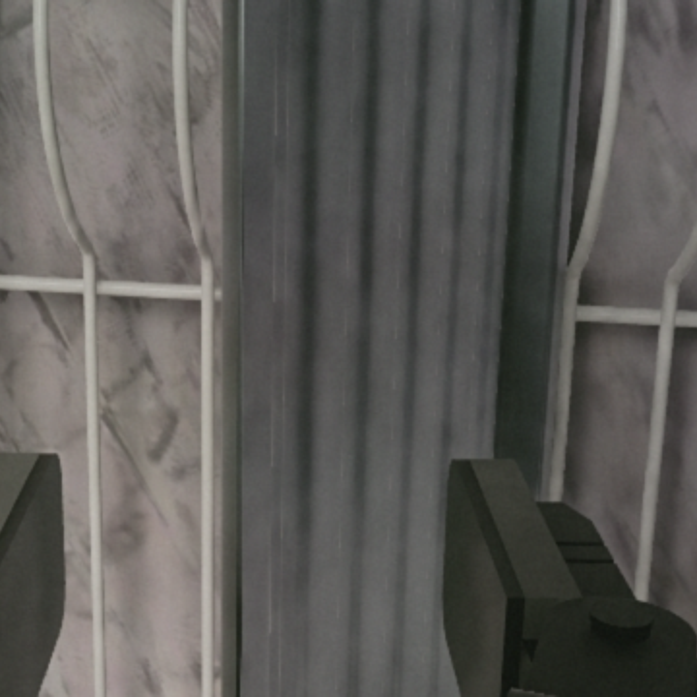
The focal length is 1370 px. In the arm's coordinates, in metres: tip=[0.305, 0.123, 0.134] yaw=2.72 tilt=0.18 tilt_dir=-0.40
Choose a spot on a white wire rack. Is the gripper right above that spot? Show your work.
White wire rack: pixel (151, 289)
Where the gripper would land: (325, 395)
Error right in the image: about -0.056 m
Error up in the image: about -0.013 m (measured in the arm's xy plane; from this camera angle, the point appears above the landing spot)
Image right, in the arm's axes = (cos(yaw), sin(yaw)) = (cos(2.72), sin(2.72)) = (-0.912, 0.409)
Image up, in the arm's axes = (-sin(yaw), cos(yaw)) = (-0.409, -0.912)
Move = error right * image right + error up * image up = -0.056 * (-0.912, 0.409) + (-0.013) * (-0.409, -0.912) = (0.056, -0.011) m
New position = tip + move = (0.305, 0.123) + (0.056, -0.011) = (0.361, 0.112) m
Distance to move = sqrt(0.056^2 + (-0.011)^2) = 0.057 m
Lined up (within 0.02 m)? 0.057 >= 0.02, so no
